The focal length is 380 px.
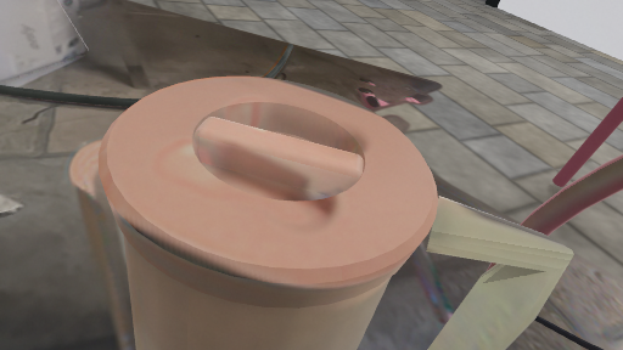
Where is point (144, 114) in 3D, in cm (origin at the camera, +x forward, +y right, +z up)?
(15.5, -6.9, 2.5)

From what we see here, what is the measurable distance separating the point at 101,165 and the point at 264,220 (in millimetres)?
60

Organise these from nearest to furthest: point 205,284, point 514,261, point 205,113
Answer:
1. point 205,284
2. point 514,261
3. point 205,113

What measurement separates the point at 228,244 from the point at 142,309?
70mm

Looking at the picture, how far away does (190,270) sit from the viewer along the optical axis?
0.360 ft

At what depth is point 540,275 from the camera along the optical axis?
0.14m

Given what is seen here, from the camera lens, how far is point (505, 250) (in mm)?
144

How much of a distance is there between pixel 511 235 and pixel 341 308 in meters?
0.07

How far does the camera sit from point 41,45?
619 millimetres

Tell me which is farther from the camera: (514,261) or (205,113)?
(205,113)

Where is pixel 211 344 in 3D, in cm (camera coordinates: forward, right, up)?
(13.8, -3.6, -6.2)

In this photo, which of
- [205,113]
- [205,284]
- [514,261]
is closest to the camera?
[205,284]

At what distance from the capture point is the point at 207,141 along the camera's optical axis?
0.15m

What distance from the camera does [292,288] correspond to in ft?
0.36

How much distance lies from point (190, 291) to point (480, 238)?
10.9cm

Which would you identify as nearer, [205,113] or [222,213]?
[222,213]

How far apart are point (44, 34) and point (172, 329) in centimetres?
67.6

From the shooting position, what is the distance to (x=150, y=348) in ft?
0.54

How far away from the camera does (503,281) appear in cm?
16.1

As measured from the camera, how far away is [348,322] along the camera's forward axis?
14.6cm

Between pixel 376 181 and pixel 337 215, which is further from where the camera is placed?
pixel 376 181

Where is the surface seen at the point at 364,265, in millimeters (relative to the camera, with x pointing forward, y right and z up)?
(116, 16, -28)

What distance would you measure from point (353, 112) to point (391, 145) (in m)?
0.03
